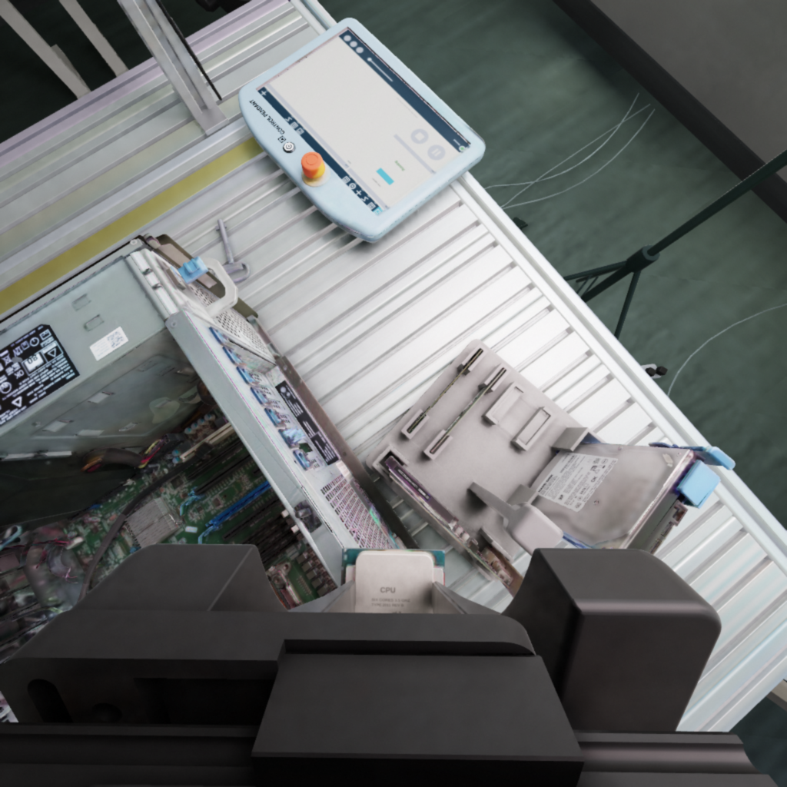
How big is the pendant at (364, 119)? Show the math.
Real size ~ 23.3 cm
Endpoints: (295, 184), (414, 74)
Size in pixels = sqrt((414 - 295)**2 + (184 - 74)**2) = 162 px
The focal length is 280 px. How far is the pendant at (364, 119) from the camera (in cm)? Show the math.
Distance = focal length * real size / size in pixels = 280 * 23.3 / 162 = 40.3 cm
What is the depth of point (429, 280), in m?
0.39
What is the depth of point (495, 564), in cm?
27.3
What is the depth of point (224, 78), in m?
0.44
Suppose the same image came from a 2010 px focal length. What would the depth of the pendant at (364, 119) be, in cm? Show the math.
Distance = focal length * real size / size in pixels = 2010 * 23.3 / 162 = 289.1 cm
